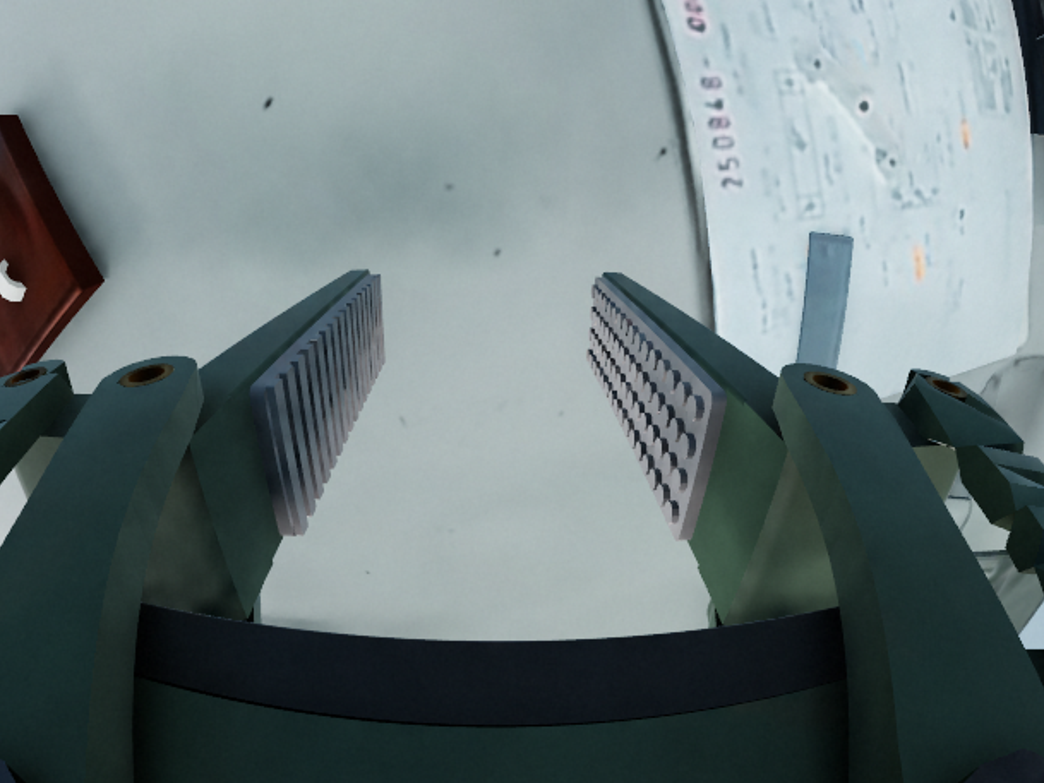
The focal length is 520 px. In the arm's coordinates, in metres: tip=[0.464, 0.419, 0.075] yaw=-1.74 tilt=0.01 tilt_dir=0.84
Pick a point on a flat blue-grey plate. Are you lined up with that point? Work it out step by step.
Flat blue-grey plate: at (828, 302)
Spot straight below the gripper: (486, 270)
Offset right in the picture ≈ 0.138 m
Offset up in the picture ≈ -0.002 m
Picture right, in the arm's axes = (cos(yaw), sin(yaw)) = (cos(-1.74), sin(-1.74)) = (-0.168, -0.986)
Picture up, in the arm's axes = (-sin(yaw), cos(yaw)) = (0.986, -0.168)
Move = offset right · picture right + offset up · picture up = 0.138 · (-0.168, -0.986) + (-0.002) · (0.986, -0.168) = (-0.025, -0.136) m
New position = tip + move = (0.464, 0.419) + (-0.025, -0.136) = (0.439, 0.283) m
Length of the move = √((-0.025)² + (-0.136)²) = 0.138 m
Lined up (within 0.02 m)? 0.138 ≥ 0.02, so no
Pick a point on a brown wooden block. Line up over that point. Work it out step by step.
Brown wooden block: at (28, 216)
Spot straight below the gripper: (486, 270)
Offset right in the picture ≈ -0.193 m
Offset up in the picture ≈ 0.038 m
Picture right, in the arm's axes = (cos(yaw), sin(yaw)) = (cos(-1.74), sin(-1.74)) = (-0.168, -0.986)
Picture up, in the arm's axes = (-sin(yaw), cos(yaw)) = (0.986, -0.168)
Move = offset right · picture right + offset up · picture up = -0.193 · (-0.168, -0.986) + 0.038 · (0.986, -0.168) = (0.070, 0.184) m
New position = tip + move = (0.464, 0.419) + (0.070, 0.184) = (0.534, 0.603) m
Length of the move = √(0.070² + 0.184²) = 0.197 m
Lined up to begin with (within 0.02 m)? 0.197 ≥ 0.02, so no
